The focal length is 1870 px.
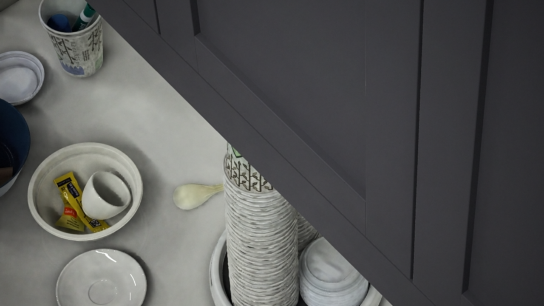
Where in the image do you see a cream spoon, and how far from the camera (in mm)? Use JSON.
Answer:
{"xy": [186, 192], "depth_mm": 2572}

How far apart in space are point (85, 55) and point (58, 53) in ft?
0.142

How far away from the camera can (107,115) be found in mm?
2664

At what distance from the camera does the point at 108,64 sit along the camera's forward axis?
2.714 meters

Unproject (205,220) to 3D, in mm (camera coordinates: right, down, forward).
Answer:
(-90, 92, 2559)

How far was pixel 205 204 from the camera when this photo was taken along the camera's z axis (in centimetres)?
257.4

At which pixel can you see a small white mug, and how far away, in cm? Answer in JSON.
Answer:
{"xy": [99, 194], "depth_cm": 256.9}

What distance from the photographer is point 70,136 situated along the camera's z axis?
264.6 cm

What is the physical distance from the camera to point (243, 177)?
7.146 ft

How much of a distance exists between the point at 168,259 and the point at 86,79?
0.331 metres

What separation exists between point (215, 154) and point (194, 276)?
197 mm

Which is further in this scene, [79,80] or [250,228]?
[79,80]

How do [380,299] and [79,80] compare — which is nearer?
[380,299]

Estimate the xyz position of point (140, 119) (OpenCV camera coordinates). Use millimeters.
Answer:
(-187, -47, 2657)

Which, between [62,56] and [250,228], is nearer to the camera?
[250,228]

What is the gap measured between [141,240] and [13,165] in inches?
8.73

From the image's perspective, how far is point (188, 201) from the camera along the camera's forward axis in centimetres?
256.8

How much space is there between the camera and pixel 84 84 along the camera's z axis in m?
2.696

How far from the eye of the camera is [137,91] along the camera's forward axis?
2.685 m
